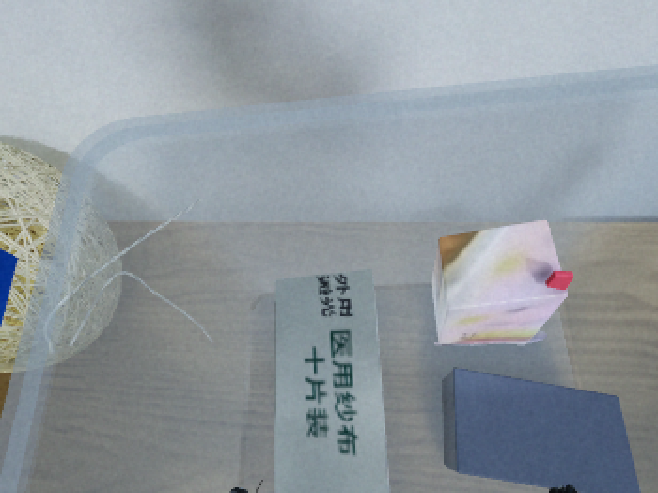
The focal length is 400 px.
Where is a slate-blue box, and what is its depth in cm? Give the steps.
Position in the image: (593, 450)
Endpoints: (535, 485), (552, 384)
Size in pixels = sqrt((552 - 535)**2 + (485 - 384)**2) = 102 px
True size ~ 4.6 cm
Distance from the camera = focal length * true size / size in pixels = 400 * 4.6 / 102 = 18.0 cm
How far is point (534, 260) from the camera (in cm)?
18.5
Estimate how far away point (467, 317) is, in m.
0.194
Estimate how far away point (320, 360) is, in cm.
18.7
